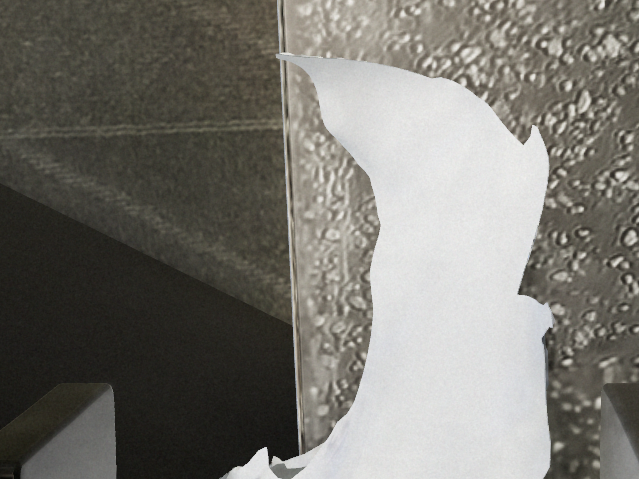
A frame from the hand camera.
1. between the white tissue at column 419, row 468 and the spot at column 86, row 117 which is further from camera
The spot at column 86, row 117
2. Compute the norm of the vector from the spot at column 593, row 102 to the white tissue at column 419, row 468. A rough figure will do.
0.09 metres
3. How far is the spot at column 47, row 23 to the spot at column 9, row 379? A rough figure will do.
0.53 metres
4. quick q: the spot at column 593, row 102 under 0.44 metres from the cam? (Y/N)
Y
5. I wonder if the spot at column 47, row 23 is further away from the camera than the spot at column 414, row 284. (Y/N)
Y
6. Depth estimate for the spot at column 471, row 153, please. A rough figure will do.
0.22 metres
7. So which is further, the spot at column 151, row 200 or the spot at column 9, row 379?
The spot at column 151, row 200
